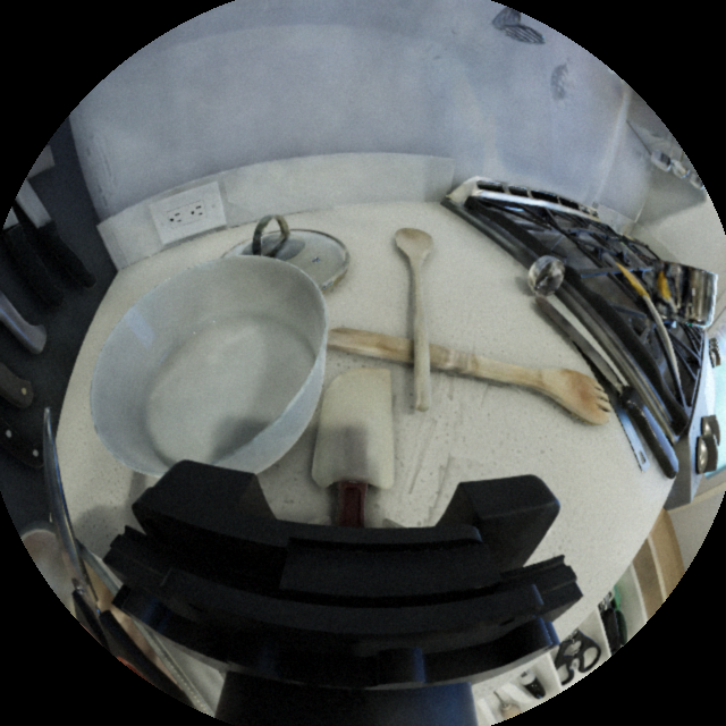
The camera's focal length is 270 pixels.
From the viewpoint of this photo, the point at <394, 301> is 26.4cm away.
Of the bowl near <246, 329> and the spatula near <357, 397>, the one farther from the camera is the bowl.
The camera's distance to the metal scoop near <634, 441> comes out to 16.4cm.
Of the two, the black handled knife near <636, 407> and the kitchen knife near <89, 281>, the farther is the kitchen knife.
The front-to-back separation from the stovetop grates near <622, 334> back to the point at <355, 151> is 14.7cm.
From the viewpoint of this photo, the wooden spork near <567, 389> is 19.6cm away.
